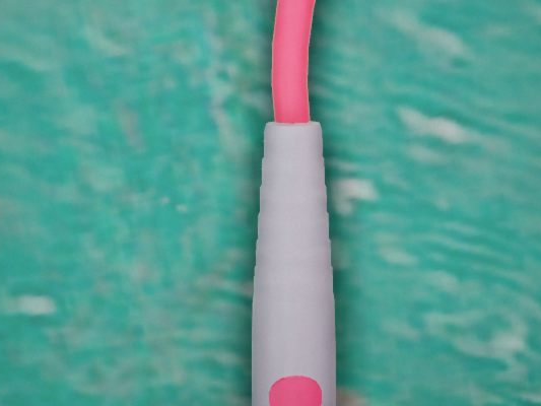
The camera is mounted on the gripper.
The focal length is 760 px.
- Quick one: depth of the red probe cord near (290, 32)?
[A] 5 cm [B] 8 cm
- [B] 8 cm
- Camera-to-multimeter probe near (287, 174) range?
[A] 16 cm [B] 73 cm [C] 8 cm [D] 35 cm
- [C] 8 cm
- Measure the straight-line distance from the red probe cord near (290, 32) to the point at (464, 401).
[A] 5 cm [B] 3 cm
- [A] 5 cm
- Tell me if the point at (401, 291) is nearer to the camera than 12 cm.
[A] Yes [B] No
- [A] Yes
